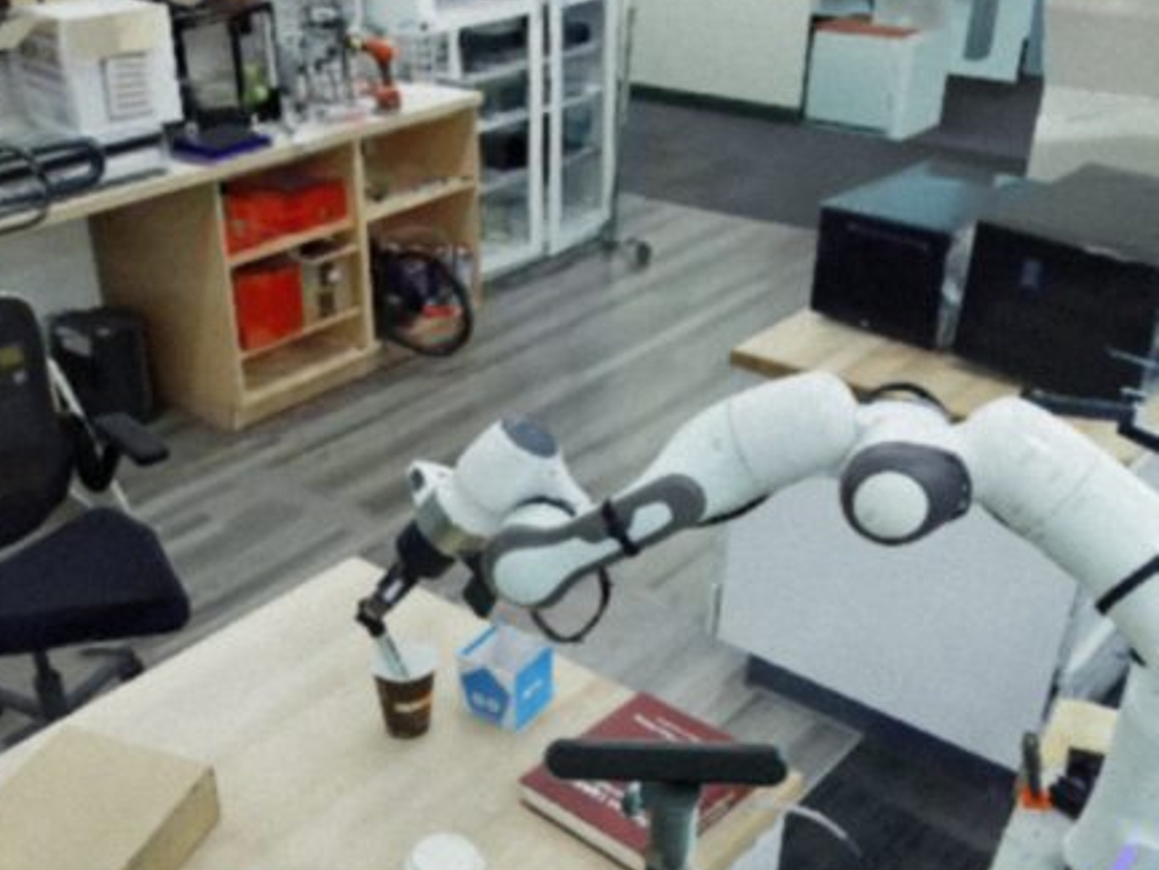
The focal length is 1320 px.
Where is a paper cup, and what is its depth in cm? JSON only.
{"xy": [416, 702], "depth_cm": 169.3}
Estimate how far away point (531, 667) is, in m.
1.718
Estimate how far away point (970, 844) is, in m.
2.770
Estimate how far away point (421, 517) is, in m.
1.538
